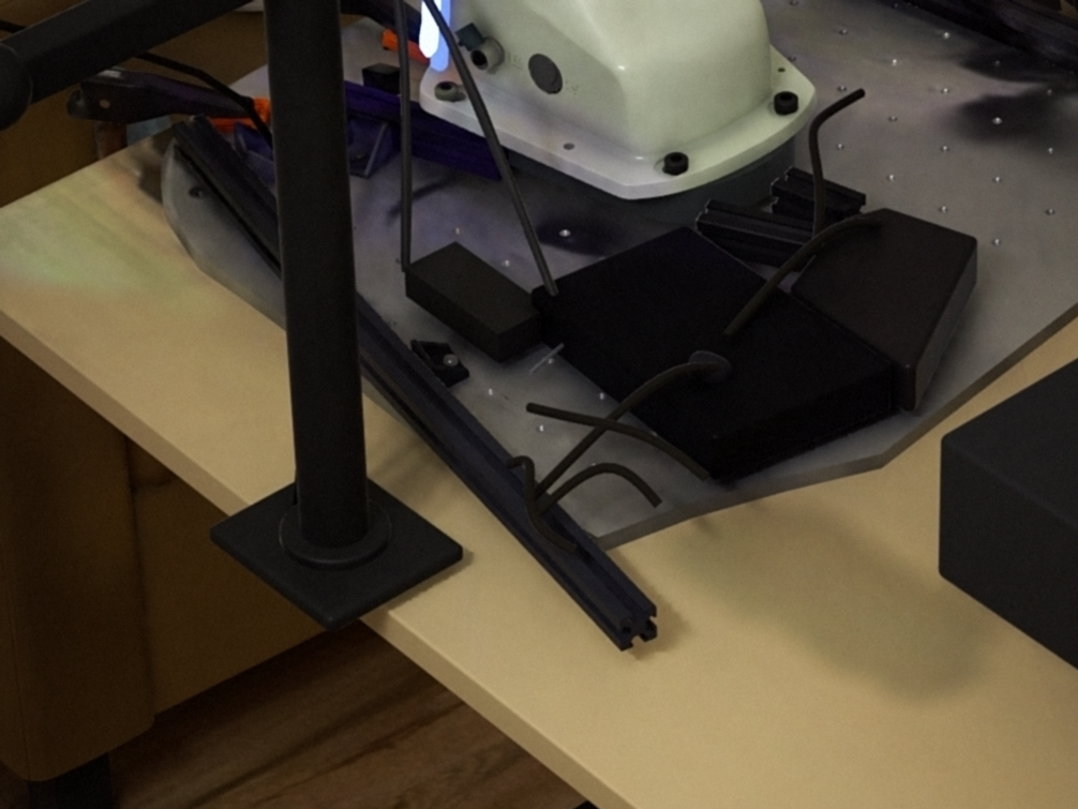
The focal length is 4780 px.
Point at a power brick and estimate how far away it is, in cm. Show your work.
Pixel: (917, 299)
Edge pixels: (810, 261), (953, 331)
Size in pixels = √((953 − 810)² + (331 − 261)²) = 159 px
Real size ≈ 8.2 cm
Distance = focal length × real size / size in pixels = 4780 × 8.2 / 159 = 246.5 cm
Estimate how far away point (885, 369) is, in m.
2.378
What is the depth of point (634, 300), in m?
2.425
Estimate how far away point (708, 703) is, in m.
2.252
